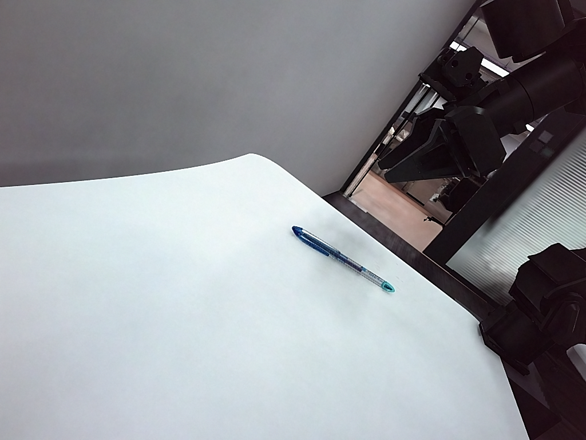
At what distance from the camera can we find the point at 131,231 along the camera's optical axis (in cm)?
25.6

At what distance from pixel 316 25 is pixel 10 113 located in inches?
35.11

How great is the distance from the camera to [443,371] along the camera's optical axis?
0.350 metres

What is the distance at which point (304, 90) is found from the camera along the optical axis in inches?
53.68

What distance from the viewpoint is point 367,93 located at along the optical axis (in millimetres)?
2128

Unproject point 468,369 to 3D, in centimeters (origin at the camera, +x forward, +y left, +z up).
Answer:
(38.6, -19.2, -16.3)

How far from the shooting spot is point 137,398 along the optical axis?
16.3cm

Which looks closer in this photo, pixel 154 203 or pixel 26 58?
pixel 154 203

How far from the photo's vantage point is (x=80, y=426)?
5.60 inches

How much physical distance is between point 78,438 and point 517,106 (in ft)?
1.389

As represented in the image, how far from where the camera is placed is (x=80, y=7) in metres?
0.525

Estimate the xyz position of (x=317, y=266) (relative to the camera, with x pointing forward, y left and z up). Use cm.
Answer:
(38.2, -2.7, -5.0)

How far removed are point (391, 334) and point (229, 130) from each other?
2.957ft

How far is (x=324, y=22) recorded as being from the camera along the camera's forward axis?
1.141m

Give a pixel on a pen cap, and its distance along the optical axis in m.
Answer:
(309, 238), 0.408 m

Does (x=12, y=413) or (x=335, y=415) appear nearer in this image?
(x=12, y=413)

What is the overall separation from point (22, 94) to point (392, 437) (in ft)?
2.159

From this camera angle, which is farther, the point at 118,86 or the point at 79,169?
the point at 79,169
